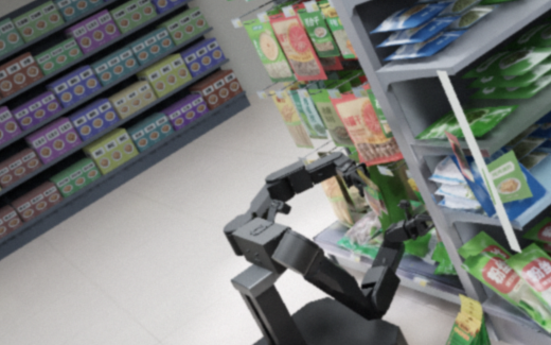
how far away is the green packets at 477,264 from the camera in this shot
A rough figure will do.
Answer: 2.7 m.
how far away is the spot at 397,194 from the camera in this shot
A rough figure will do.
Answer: 3.4 m.
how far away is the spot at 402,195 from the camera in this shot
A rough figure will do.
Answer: 3.4 m.
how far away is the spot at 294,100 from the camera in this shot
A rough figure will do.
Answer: 3.6 m.
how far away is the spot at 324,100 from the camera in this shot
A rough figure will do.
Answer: 3.3 m.
